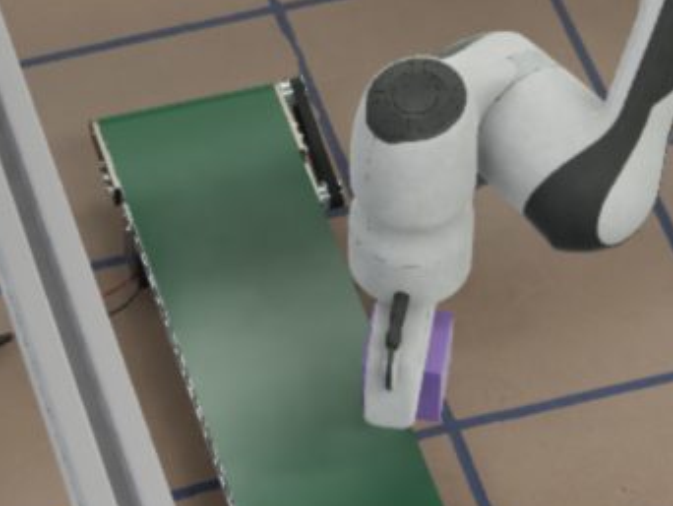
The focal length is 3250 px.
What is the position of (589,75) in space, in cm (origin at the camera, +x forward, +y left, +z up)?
(279.6, -21.8, 15.2)

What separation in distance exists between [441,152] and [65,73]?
667 millimetres

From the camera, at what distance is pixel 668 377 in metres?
2.587

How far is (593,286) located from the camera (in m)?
2.645

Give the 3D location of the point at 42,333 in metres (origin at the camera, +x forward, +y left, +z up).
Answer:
(1.167, 0.106, -0.029)

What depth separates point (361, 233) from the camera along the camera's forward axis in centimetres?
227.6

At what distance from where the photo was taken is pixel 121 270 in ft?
8.667

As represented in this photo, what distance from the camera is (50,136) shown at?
273.3cm

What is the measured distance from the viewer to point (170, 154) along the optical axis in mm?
2631

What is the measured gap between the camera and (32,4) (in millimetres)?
2832

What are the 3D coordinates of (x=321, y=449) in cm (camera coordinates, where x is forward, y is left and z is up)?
(244.4, 1.1, -14.8)

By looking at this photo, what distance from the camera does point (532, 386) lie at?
2.577m

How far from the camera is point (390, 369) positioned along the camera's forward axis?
226.8 centimetres
